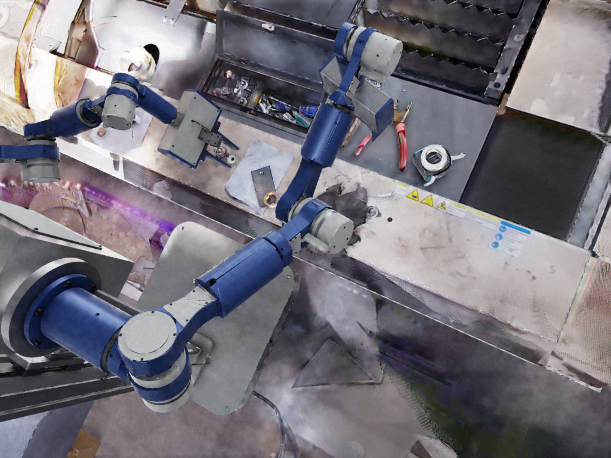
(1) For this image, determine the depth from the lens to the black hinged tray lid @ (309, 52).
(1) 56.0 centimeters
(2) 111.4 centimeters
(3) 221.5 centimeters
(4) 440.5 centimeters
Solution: (2)
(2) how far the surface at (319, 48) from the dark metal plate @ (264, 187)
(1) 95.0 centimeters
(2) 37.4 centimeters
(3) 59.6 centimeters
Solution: (2)
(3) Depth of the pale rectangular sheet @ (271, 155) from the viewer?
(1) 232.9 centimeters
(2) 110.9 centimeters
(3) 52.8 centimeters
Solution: (2)
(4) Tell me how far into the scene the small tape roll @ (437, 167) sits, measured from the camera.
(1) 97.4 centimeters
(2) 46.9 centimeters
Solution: (1)
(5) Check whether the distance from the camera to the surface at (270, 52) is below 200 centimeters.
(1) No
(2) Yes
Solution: (2)
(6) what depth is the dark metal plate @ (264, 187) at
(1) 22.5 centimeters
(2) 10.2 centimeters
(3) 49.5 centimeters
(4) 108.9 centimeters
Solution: (4)
